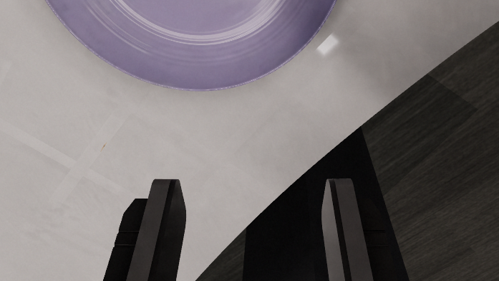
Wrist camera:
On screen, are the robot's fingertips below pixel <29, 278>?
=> no
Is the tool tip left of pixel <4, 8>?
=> no
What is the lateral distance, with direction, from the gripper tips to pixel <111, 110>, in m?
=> left: 0.122 m
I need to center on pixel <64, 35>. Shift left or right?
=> left
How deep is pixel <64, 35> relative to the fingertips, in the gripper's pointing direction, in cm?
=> about 19.6 cm
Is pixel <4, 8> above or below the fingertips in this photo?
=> above
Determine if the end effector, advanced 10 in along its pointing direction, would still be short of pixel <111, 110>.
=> no
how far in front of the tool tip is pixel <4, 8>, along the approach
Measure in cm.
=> about 20.1 cm
